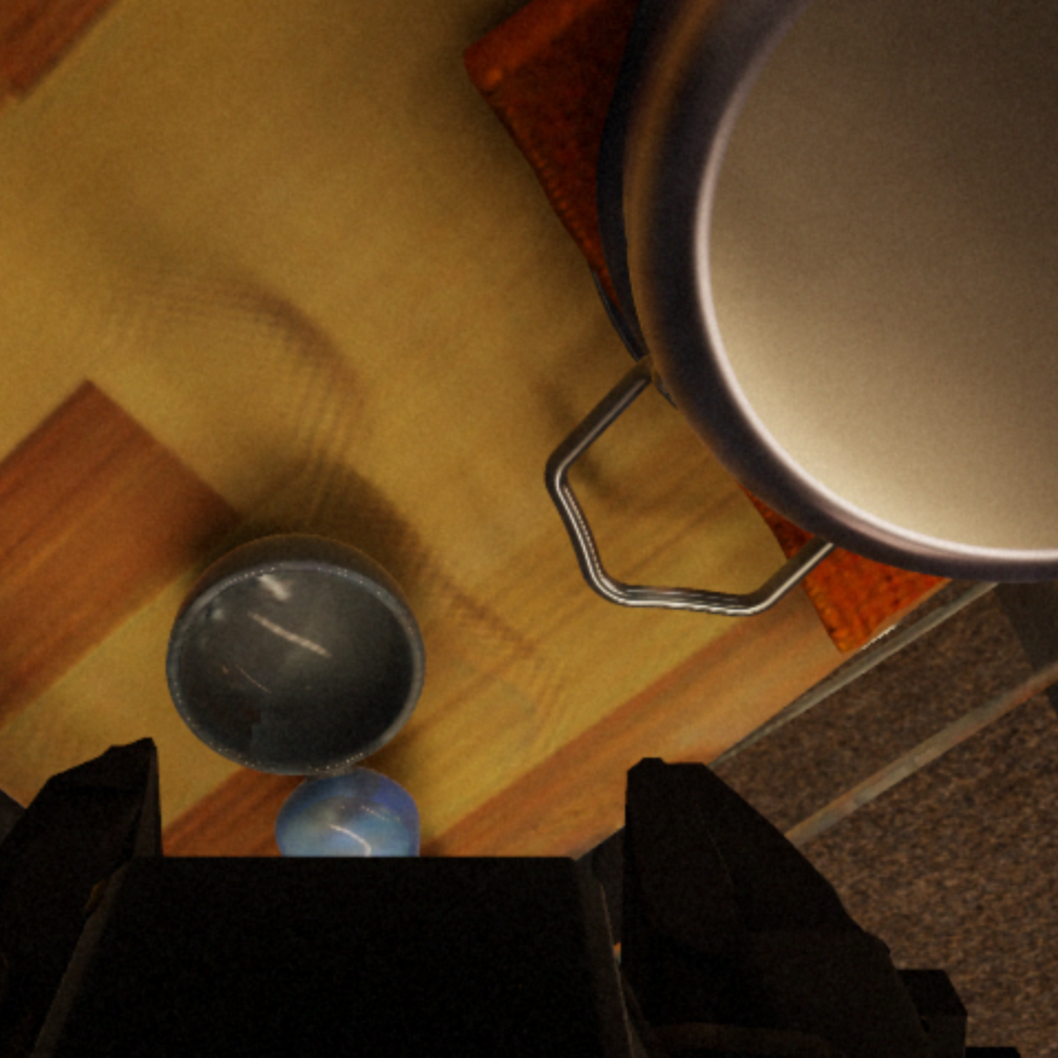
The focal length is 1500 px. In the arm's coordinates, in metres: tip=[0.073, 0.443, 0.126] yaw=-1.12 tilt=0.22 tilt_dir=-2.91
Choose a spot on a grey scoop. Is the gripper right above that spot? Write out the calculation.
Grey scoop: pixel (279, 619)
Where the gripper would land: (426, 532)
Error right in the picture ≈ -0.021 m
Error up in the picture ≈ -0.013 m
Picture right, in the arm's axes = (cos(yaw), sin(yaw)) = (cos(-1.12), sin(-1.12)) = (0.436, -0.900)
Picture up, in the arm's axes = (-sin(yaw), cos(yaw)) = (0.900, 0.436)
Move = error right * picture right + error up * picture up = -0.021 * (0.436, -0.900) + (-0.013) * (0.900, 0.436) = (-0.021, 0.013) m
Goal = tip + move = (0.073, 0.443) + (-0.021, 0.013) = (0.052, 0.456) m
Distance to move = sqrt((-0.021)^2 + 0.013^2) = 0.025 m
Lined up (within 0.02 m)? 0.025 >= 0.02, so no
